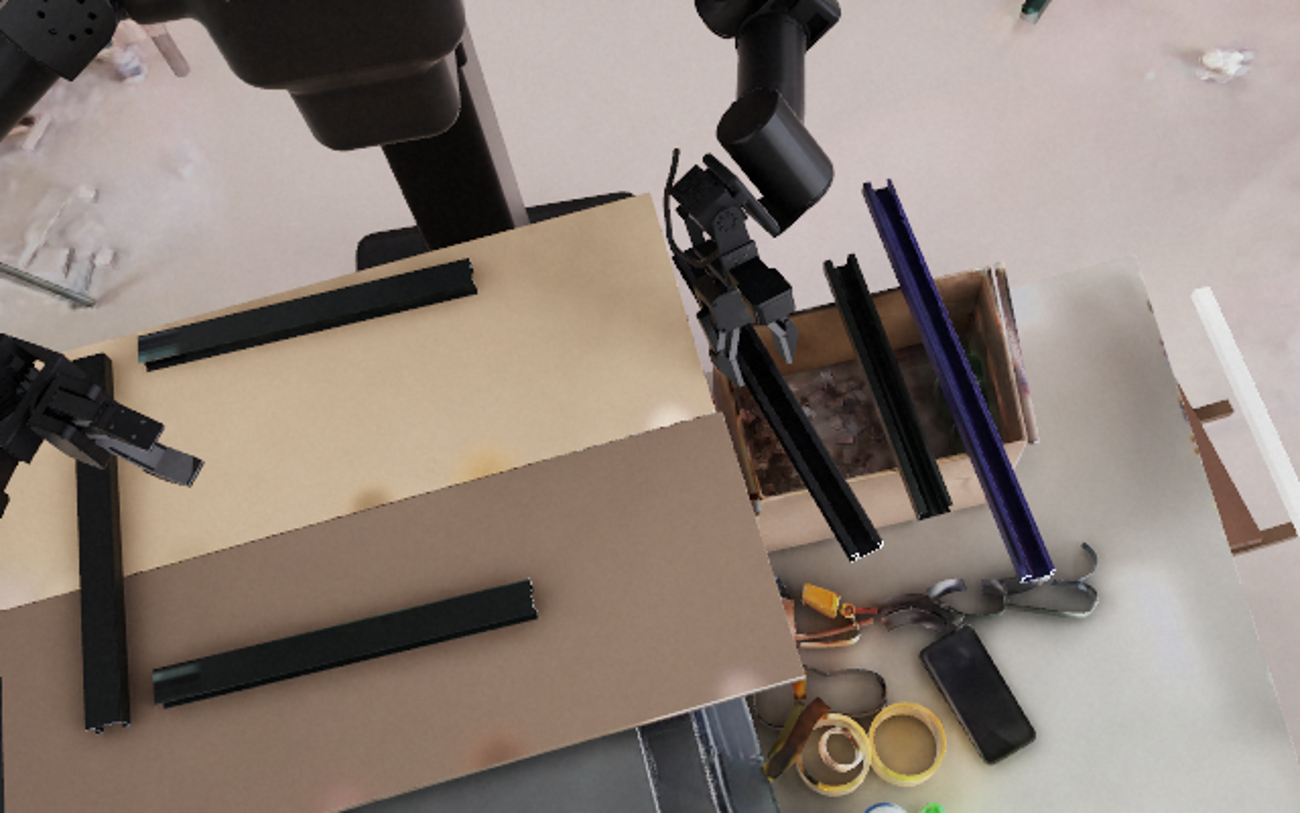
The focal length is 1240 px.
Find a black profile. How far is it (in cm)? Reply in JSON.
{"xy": [758, 362], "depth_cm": 145.5}
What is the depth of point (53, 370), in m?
1.12
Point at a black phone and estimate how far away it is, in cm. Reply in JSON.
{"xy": [984, 724], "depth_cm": 143.6}
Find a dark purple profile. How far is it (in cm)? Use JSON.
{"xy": [967, 409], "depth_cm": 140.8}
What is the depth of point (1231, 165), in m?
2.57
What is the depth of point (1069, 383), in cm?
161.6
